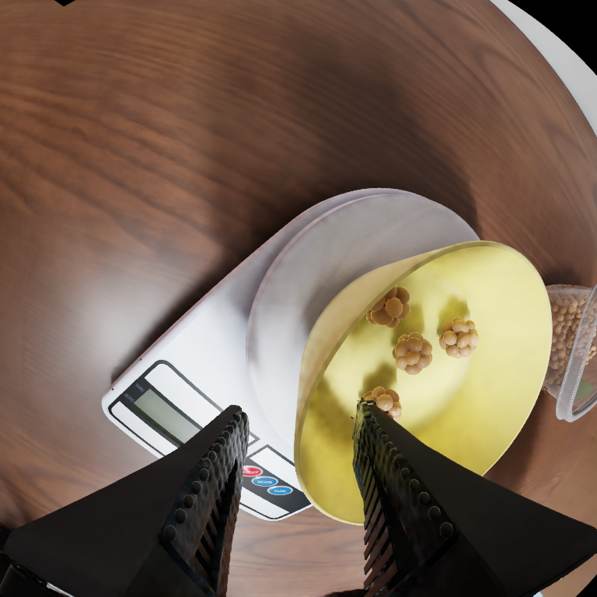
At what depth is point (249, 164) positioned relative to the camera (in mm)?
133

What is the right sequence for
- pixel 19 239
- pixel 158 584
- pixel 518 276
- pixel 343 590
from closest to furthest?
pixel 158 584 < pixel 518 276 < pixel 19 239 < pixel 343 590

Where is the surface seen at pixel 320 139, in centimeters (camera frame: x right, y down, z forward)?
(1.2, -8.4, 13.8)

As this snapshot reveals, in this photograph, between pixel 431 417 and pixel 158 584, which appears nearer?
pixel 158 584

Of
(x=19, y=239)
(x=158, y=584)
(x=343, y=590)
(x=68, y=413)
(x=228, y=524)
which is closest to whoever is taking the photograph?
(x=158, y=584)

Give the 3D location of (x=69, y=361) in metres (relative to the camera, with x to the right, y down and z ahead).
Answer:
(-0.135, 0.037, 0.132)

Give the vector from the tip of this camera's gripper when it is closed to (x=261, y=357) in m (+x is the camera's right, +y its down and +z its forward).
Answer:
(-0.015, -0.018, 0.023)

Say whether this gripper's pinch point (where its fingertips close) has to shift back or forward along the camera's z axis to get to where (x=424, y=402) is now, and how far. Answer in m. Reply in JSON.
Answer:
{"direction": "forward", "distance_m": 0.045}

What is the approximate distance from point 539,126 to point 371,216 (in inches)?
9.19

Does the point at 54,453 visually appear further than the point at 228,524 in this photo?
Yes

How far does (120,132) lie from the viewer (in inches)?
4.47

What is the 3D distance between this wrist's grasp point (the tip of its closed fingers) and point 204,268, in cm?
8.7

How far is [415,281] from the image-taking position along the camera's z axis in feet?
0.40

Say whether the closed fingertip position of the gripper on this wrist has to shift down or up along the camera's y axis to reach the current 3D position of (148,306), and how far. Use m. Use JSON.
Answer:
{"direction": "up", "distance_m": 0.037}

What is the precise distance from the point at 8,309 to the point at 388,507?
0.21 m

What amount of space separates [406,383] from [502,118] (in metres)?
0.21

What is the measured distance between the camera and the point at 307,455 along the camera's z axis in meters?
0.09

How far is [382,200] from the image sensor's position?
0.370 ft

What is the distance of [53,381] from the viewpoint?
0.13m

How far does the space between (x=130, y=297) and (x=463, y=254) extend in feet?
0.50

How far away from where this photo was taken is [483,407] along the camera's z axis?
0.404 feet

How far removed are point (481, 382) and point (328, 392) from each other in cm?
8.4

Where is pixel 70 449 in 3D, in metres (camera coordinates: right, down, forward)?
(-0.161, 0.107, 0.142)

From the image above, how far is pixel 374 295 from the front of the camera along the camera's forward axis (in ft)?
0.22

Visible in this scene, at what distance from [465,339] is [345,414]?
64 mm

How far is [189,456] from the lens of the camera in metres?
0.05
